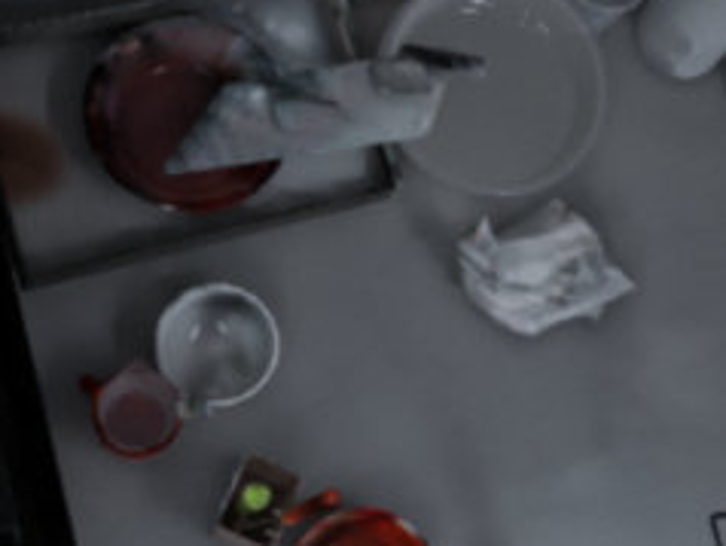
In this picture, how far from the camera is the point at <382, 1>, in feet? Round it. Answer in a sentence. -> Along the camera's viewing axis, the point at <382, 1> is 7 feet out.
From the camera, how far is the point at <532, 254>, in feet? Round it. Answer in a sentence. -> The picture puts the point at <532, 254> at a depth of 7 feet.
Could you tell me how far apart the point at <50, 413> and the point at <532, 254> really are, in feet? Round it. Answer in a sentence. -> In the real scene, the point at <50, 413> and the point at <532, 254> are separated by 2 feet, point to point.
